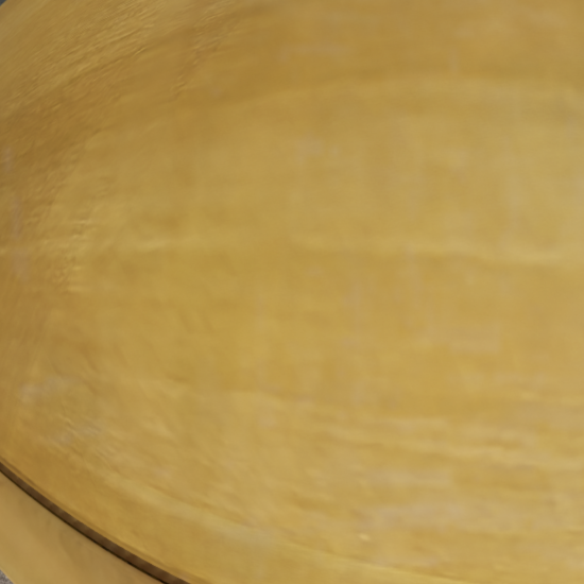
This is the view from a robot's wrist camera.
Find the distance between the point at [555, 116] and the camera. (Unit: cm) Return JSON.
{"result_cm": 19.8}
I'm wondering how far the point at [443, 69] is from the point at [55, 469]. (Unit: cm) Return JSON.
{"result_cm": 53.8}
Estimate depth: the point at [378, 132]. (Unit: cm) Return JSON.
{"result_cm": 24.7}
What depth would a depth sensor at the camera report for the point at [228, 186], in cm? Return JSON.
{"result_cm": 29.3}
